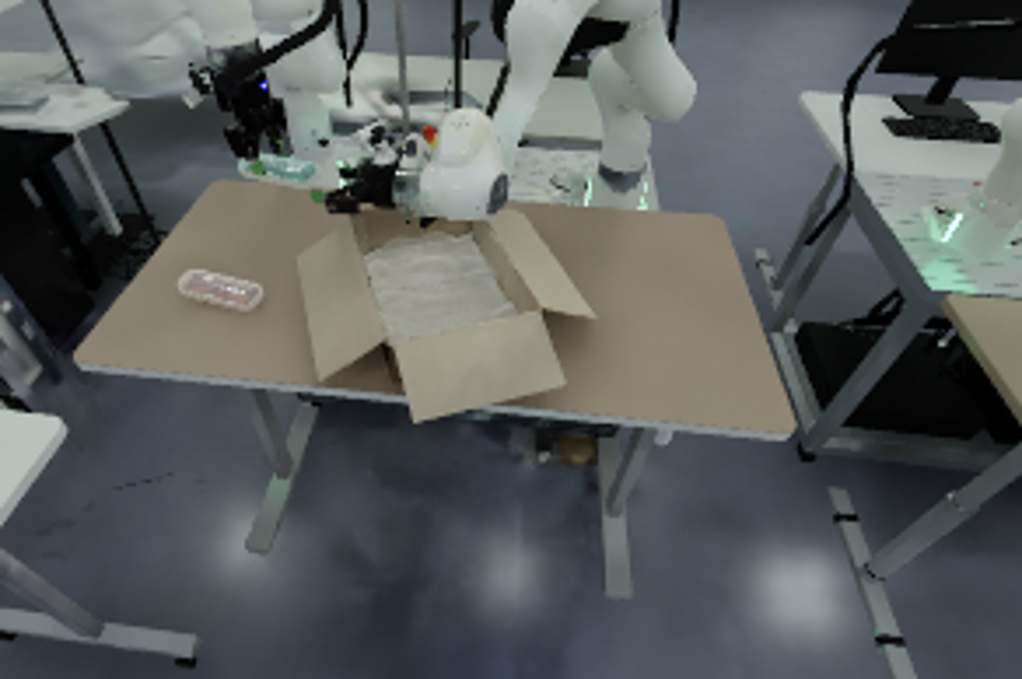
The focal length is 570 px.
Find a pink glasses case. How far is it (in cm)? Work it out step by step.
Pixel: (229, 295)
Edges: (178, 279), (262, 300)
Span in the image = √((262 - 178)² + (300 - 279)²) = 87 px
True span ≈ 16.8 cm
Distance from the camera = focal length · true span / span in the image = 570 · 16.8 / 87 = 110.1 cm
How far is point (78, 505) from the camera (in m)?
1.74
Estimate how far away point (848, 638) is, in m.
1.49
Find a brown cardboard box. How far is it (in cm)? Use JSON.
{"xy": [446, 372], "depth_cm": 85.1}
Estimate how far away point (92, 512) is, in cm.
172.1
